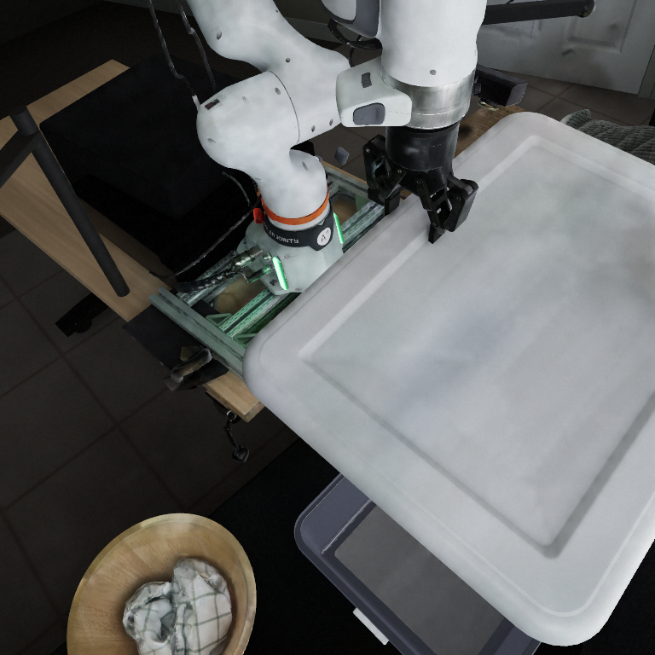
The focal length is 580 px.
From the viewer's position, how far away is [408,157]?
58.6cm

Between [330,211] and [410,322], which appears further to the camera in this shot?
[330,211]

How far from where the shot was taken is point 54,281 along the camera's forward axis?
2291mm

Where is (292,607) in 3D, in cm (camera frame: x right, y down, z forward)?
(-6.3, 51.3, 105.4)

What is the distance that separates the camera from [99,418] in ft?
6.158

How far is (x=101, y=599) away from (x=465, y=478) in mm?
761

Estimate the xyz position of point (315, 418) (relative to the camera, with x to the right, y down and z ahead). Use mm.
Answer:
(-12, 89, 561)

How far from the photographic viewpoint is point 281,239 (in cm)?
99.2

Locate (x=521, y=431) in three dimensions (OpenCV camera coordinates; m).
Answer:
(0.191, 0.103, 0.565)

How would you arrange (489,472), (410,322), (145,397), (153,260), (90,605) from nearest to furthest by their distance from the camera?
(489,472)
(410,322)
(90,605)
(153,260)
(145,397)

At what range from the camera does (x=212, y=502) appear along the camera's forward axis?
1.661 m

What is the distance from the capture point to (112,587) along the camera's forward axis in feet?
3.303

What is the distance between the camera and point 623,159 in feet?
2.466

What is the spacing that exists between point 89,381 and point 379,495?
1.687m

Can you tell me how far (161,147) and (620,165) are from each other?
0.831 meters

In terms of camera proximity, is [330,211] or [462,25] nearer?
[462,25]

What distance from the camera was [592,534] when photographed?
0.495 meters

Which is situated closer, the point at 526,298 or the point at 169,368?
the point at 526,298

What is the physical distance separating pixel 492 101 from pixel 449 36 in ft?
0.444

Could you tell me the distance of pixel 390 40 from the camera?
1.653ft

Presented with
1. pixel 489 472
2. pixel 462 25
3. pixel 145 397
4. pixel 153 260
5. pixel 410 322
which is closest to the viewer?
pixel 462 25

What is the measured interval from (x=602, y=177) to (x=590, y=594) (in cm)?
51.5

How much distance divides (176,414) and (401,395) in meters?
1.404
